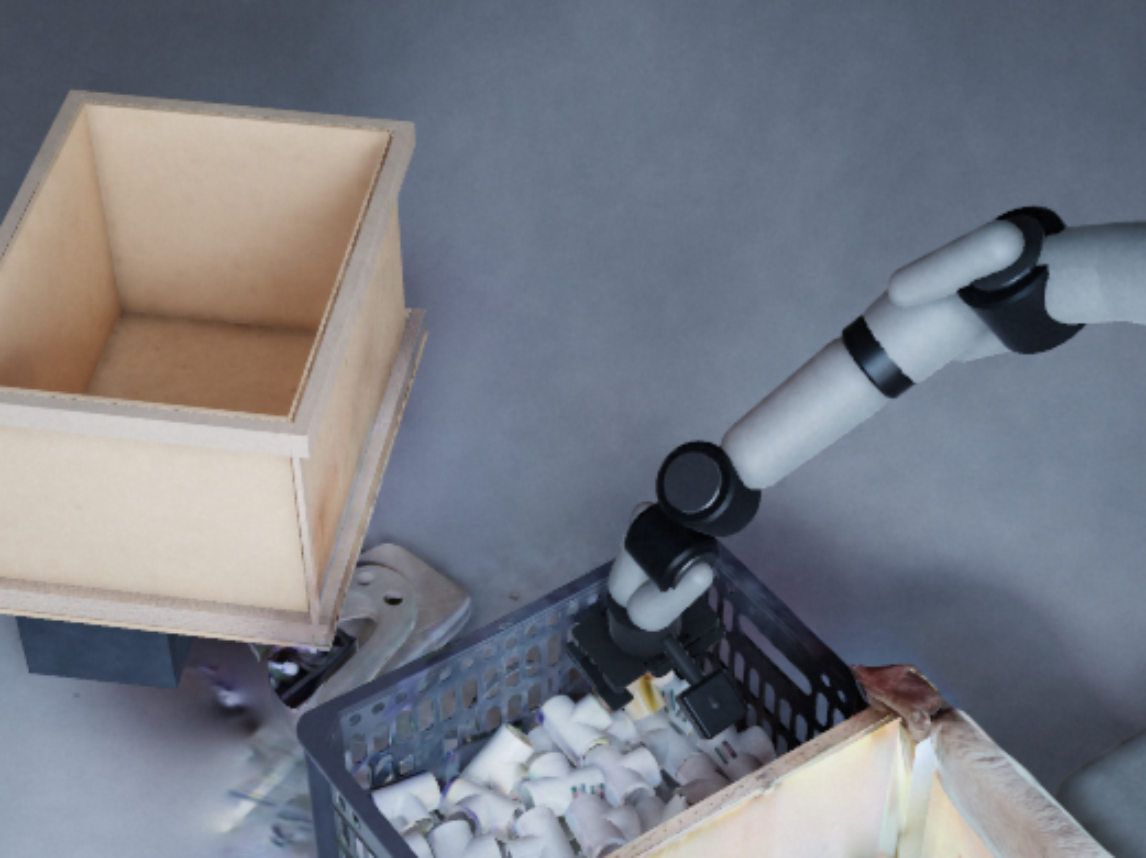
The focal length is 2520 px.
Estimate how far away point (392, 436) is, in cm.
229.1
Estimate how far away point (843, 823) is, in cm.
192.5
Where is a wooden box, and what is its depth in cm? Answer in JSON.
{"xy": [232, 379], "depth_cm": 234.8}
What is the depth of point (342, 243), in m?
2.313
